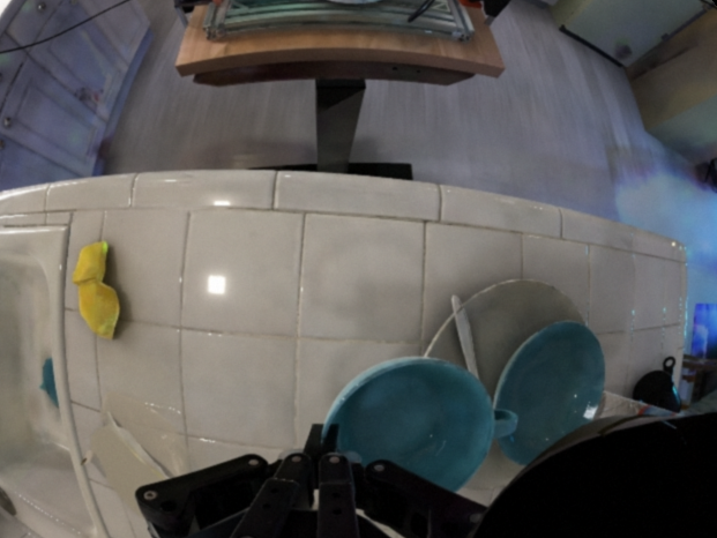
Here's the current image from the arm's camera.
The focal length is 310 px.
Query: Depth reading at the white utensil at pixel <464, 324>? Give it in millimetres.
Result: around 248 mm
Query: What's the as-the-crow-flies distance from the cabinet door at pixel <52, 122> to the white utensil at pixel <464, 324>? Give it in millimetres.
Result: around 1450 mm
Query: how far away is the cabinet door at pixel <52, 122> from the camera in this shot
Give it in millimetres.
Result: around 658 mm
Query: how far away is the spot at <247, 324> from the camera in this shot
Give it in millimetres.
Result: around 258 mm
